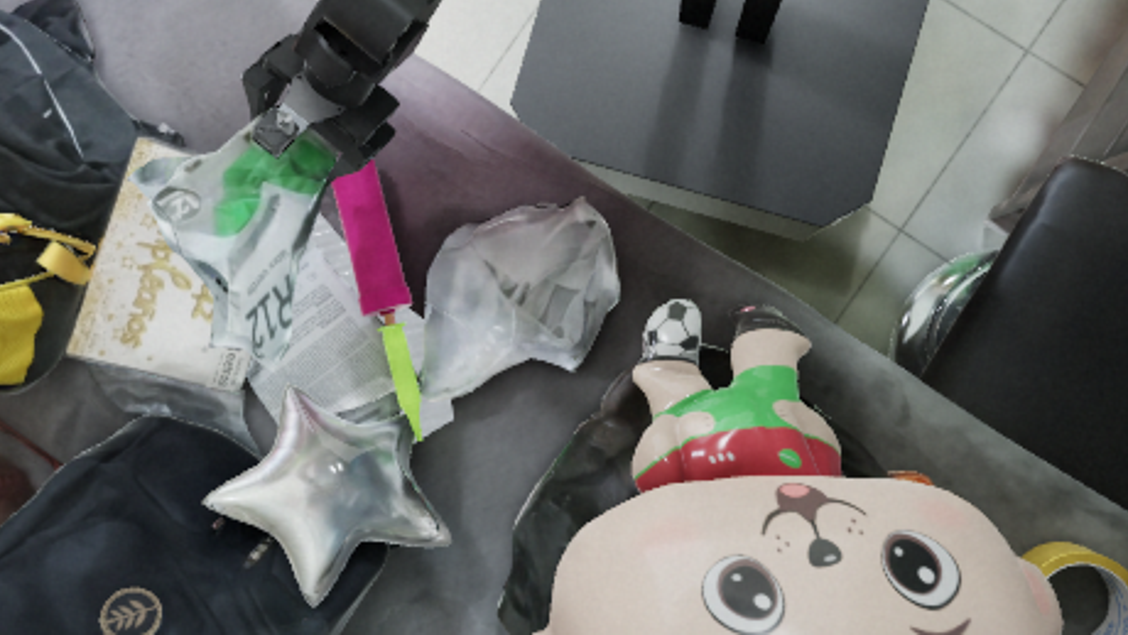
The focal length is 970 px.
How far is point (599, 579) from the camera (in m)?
0.663
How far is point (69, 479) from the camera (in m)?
0.899
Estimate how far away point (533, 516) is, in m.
0.945
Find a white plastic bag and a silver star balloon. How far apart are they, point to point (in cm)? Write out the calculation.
White plastic bag: pixel (523, 266), depth ≈ 94.8 cm
Silver star balloon: pixel (354, 498), depth ≈ 88.6 cm
Offset across the image ≈ 26.2 cm
Depth offset = 94.8 − 88.6 = 6.2 cm
Distance = √(offset across the image² + depth offset²) = √(26.2² + 6.2²) = 26.9 cm
